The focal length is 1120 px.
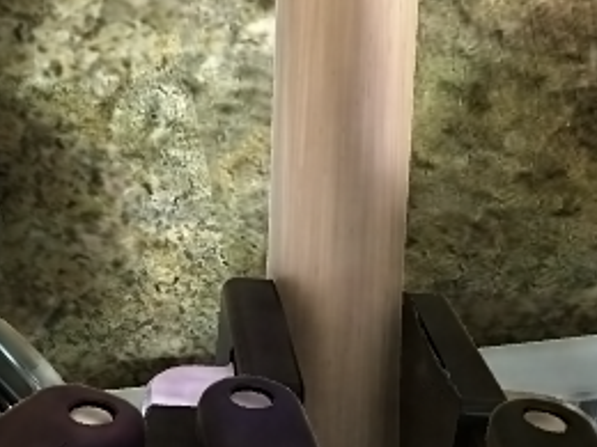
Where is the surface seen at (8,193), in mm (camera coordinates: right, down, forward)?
(-151, -15, 570)

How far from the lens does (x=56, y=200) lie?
1.885 feet

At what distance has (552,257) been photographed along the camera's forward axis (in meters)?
0.617

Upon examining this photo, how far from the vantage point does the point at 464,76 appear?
0.538m

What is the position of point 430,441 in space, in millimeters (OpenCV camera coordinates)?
(17, 29, 151)

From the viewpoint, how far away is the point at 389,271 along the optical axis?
0.555ft

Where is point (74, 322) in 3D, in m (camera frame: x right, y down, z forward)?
(-0.129, 0.057, 0.635)

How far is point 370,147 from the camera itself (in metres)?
0.171

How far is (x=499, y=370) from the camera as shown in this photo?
569 millimetres

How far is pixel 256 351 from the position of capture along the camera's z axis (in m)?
0.145

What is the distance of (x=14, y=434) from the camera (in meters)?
0.112

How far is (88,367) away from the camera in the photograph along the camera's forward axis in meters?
0.661

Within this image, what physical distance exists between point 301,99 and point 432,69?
0.370 meters
